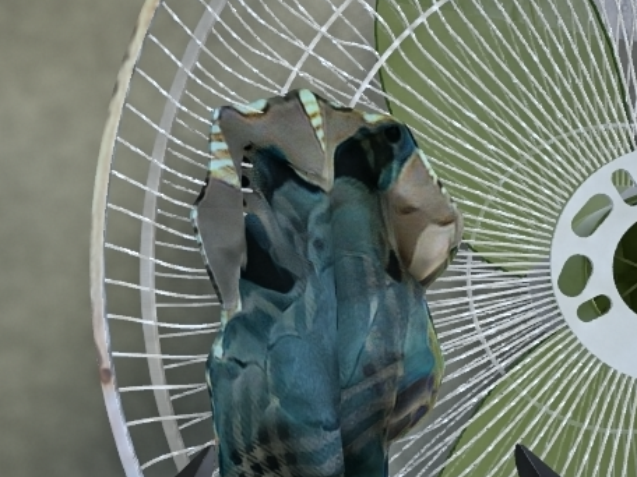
the teal checked rag at <289, 381> z-depth (m): 0.221
pixel <316, 445> distance from viewpoint (m): 0.216
pixel <615, 310> camera range (m): 0.235
pixel <579, 274> depth from viewpoint (m): 0.250
distance camera to pixel <423, 307> (m): 0.236
the teal checked rag at <289, 381> / pixel <423, 307> distance (m): 0.060
camera-to-pixel <436, 226> distance (m): 0.237
pixel <354, 264> distance from viewpoint (m): 0.238
